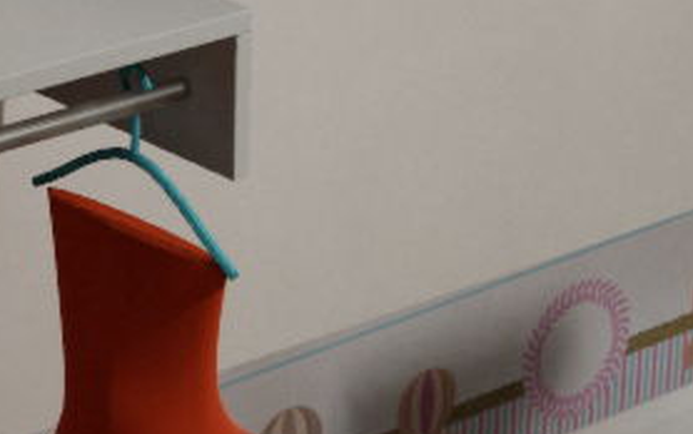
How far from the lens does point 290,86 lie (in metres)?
3.180

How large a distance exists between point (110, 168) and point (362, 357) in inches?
13.01

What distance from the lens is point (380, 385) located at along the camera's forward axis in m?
3.346

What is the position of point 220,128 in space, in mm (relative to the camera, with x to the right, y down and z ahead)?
(-81, -57, 2810)

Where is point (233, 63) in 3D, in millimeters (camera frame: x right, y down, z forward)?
(-72, -97, 2785)

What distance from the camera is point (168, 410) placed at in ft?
9.306

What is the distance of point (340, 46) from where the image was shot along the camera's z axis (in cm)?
320.3

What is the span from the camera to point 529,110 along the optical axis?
3.368 metres

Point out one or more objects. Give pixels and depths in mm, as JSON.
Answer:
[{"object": "teal clothes hanger", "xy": [58, 170], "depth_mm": 2884}]

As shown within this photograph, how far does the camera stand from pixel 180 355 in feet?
9.254

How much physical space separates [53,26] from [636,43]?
31.70 inches

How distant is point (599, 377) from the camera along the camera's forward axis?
11.559ft

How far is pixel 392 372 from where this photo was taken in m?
3.351
